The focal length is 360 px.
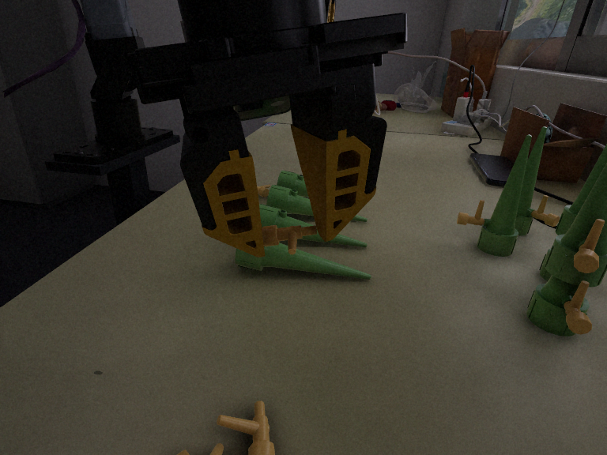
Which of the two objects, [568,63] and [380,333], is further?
[568,63]

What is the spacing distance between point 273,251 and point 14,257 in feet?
6.195

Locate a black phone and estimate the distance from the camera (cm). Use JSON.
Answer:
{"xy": [496, 167], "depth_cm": 55.6}

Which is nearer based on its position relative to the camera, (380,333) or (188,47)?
(188,47)

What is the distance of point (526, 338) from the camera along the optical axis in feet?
0.749

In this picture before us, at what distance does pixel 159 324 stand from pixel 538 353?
0.231 meters

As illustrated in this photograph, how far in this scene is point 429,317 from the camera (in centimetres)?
24.3

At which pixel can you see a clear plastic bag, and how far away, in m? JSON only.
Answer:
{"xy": [422, 103], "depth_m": 1.133}

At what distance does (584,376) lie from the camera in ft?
0.664

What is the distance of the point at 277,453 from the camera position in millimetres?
157

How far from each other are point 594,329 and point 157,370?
274mm

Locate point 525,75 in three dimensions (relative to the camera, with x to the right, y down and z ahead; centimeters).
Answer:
(48.3, -33.0, 78.8)

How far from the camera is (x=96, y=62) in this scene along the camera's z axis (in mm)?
481

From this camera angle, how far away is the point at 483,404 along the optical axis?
0.183 m

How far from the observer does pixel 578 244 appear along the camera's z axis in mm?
212

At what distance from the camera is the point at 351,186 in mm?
167

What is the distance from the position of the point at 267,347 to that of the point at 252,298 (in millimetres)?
47

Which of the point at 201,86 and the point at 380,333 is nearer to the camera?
the point at 201,86

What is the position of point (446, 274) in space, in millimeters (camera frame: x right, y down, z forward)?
(115, 38, 292)
